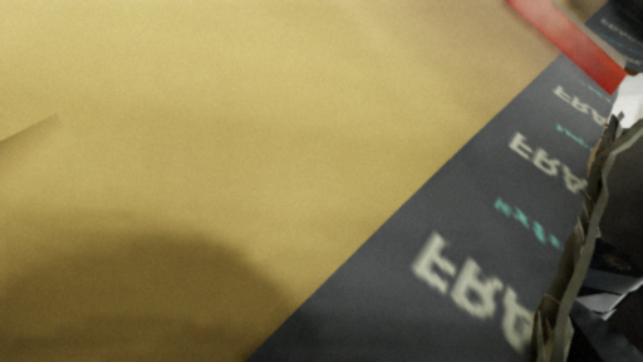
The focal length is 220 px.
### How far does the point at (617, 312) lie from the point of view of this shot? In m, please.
0.163 m

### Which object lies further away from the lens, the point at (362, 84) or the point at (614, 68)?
The point at (614, 68)

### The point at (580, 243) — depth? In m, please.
0.032 m

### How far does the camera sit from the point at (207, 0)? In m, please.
0.034 m

